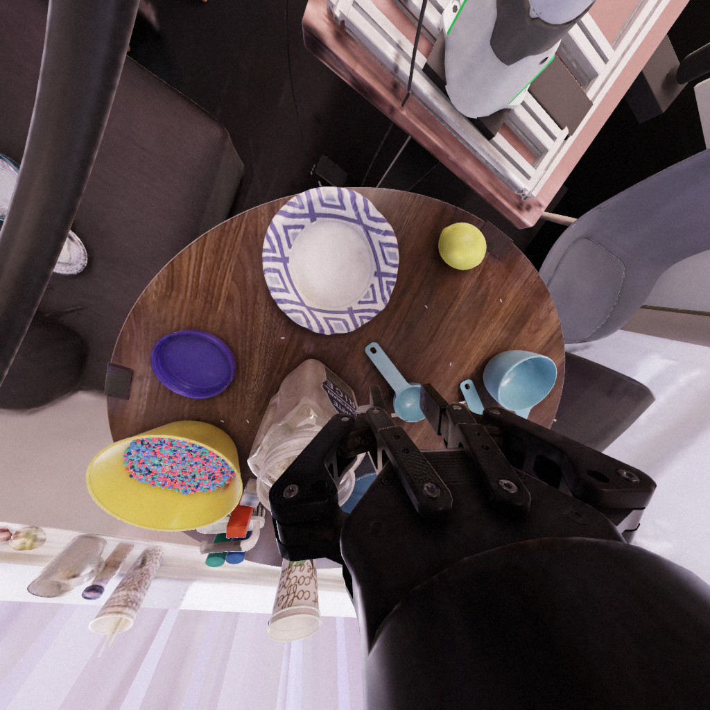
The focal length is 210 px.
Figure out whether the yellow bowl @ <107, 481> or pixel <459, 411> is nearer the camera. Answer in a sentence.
Of pixel <459, 411> and the yellow bowl @ <107, 481>, the camera is closer to pixel <459, 411>.
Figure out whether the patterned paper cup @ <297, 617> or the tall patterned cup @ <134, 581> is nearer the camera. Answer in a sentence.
Of the tall patterned cup @ <134, 581> and the patterned paper cup @ <297, 617>, the camera is closer to the patterned paper cup.
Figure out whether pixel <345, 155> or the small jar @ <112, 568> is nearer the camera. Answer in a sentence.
Of the small jar @ <112, 568> and pixel <345, 155>, the camera is closer to the small jar @ <112, 568>.
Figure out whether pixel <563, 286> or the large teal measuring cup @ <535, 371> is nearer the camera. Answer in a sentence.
Of the large teal measuring cup @ <535, 371> and pixel <563, 286>, the camera is closer to the large teal measuring cup @ <535, 371>.
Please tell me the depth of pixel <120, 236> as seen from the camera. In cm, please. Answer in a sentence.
The estimated depth of pixel <120, 236> from the camera is 74.1 centimeters.
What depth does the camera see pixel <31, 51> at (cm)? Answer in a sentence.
The estimated depth of pixel <31, 51> from the camera is 56.8 centimeters.
